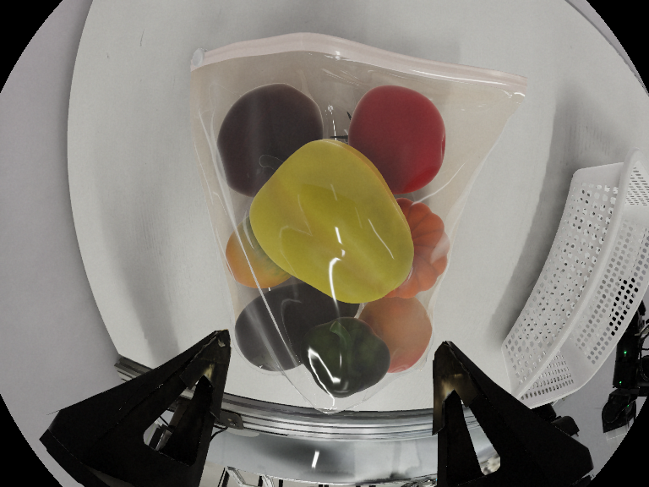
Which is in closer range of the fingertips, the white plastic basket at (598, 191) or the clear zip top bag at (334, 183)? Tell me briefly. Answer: Should be the clear zip top bag.
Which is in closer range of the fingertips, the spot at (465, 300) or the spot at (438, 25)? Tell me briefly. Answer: Should be the spot at (465, 300).
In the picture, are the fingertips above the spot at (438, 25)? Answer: No.
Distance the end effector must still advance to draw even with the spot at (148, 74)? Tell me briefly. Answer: Approx. 16.0cm.
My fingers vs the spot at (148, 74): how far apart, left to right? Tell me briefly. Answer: Roughly 20.4cm left.
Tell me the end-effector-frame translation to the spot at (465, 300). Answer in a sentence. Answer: It's 15.7cm right, 10.0cm down and 14.2cm forward.
